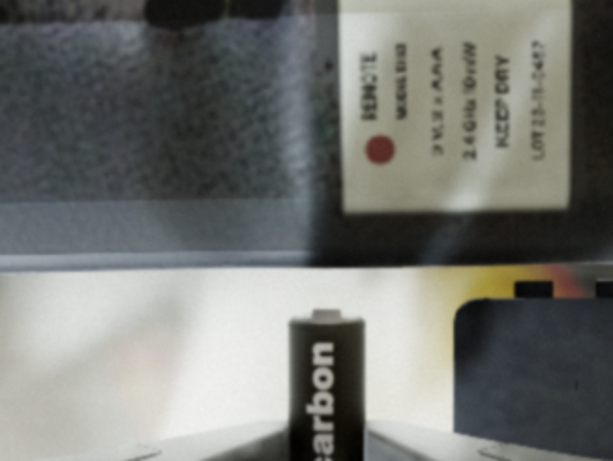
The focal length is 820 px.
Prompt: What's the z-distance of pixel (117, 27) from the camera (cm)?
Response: 10.1 centimetres

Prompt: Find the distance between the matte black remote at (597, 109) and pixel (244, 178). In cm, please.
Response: 4.3 centimetres

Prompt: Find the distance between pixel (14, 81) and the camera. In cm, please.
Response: 10.2 centimetres

